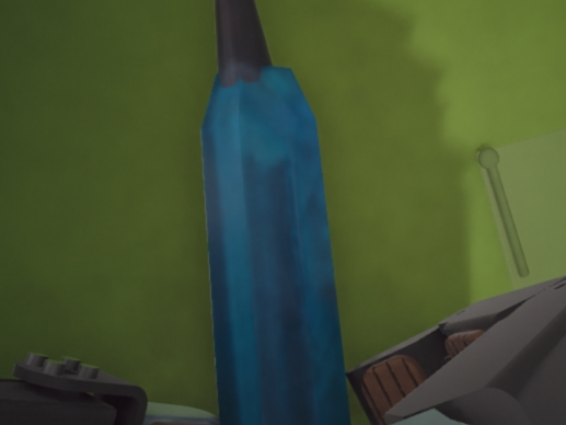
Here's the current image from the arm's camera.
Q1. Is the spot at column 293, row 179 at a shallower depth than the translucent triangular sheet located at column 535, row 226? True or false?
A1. true

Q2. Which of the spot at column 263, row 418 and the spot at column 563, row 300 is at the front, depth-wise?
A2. Between the spot at column 263, row 418 and the spot at column 563, row 300, the one closer to the camera is the spot at column 563, row 300.

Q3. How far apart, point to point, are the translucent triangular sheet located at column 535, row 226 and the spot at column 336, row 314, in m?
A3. The distance from the translucent triangular sheet located at column 535, row 226 to the spot at column 336, row 314 is 0.068 meters.

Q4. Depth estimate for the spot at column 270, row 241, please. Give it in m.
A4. The z-distance from the camera to the spot at column 270, row 241 is 0.132 meters.

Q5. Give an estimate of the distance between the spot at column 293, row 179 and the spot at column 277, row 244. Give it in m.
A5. In the real scene, the spot at column 293, row 179 and the spot at column 277, row 244 are separated by 0.014 meters, point to point.

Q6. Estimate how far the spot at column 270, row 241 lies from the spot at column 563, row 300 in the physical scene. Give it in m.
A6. The straight-line distance between the spot at column 563, row 300 and the spot at column 270, row 241 is 0.068 meters.

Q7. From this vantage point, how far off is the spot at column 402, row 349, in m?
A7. The scene depth at the spot at column 402, row 349 is 0.134 meters.

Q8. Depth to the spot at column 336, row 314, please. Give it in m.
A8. The distance from the camera to the spot at column 336, row 314 is 0.140 meters.

